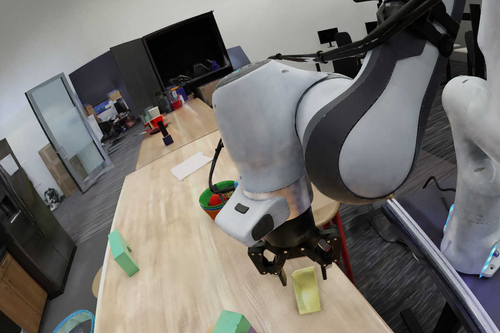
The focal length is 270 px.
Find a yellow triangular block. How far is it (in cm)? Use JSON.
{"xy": [309, 305], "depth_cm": 43.9}
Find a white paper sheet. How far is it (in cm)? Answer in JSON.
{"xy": [200, 157], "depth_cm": 114.4}
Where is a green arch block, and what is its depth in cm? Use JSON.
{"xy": [116, 242], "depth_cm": 64.9}
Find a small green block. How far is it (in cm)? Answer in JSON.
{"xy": [234, 324], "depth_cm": 37.3}
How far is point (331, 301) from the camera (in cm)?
44.5
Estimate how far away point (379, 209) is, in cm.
200.8
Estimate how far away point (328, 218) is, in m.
1.08
